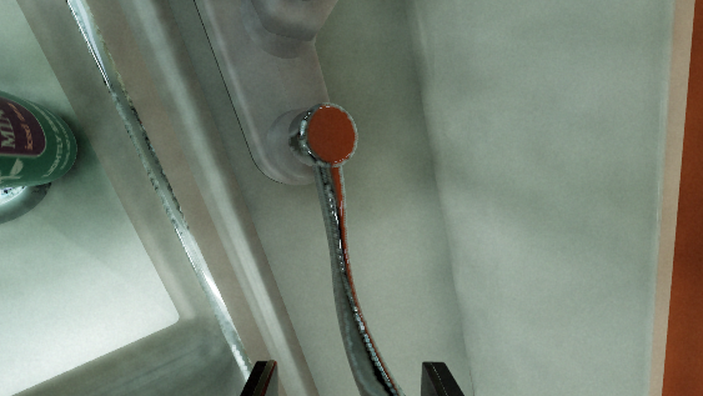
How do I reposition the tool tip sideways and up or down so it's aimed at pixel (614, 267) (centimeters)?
Right by 10.9 cm; up by 3.5 cm
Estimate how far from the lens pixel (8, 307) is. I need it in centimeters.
Roughly 19.3 cm
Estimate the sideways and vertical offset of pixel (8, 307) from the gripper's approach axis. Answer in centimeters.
Left by 24.0 cm; down by 1.9 cm
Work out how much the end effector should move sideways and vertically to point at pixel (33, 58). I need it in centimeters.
Left by 20.5 cm; up by 15.2 cm
